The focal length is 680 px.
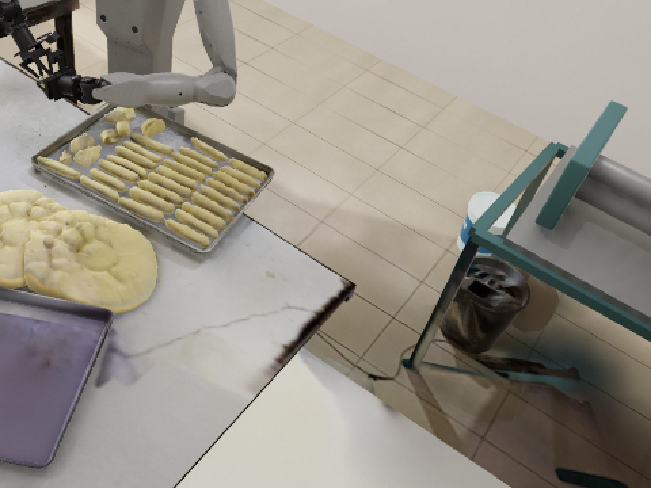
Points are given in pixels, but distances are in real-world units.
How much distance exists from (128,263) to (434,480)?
3.185 feet

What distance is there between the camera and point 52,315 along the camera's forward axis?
5.684ft

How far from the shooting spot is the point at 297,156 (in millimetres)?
3905

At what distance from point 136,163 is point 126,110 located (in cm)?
24.4

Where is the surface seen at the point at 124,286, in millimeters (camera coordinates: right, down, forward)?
(-537, 114, 1802)

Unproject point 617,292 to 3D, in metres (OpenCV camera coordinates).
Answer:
(0.970, 0.160, 2.308)

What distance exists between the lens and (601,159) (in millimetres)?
2445

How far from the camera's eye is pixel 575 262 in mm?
2374

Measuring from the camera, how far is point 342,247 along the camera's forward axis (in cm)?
345.8

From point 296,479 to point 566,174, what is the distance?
4.533 ft

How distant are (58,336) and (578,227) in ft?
5.941

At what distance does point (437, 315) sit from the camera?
275.2 centimetres

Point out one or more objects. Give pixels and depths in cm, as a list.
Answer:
- dough strip (151, 202): 203.3 cm

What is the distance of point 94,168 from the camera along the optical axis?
2085 mm

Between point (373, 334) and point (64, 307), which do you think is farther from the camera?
point (373, 334)

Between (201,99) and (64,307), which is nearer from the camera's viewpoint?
(64,307)

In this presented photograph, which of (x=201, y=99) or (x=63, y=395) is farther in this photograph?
(x=201, y=99)

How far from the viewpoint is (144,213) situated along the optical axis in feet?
6.582
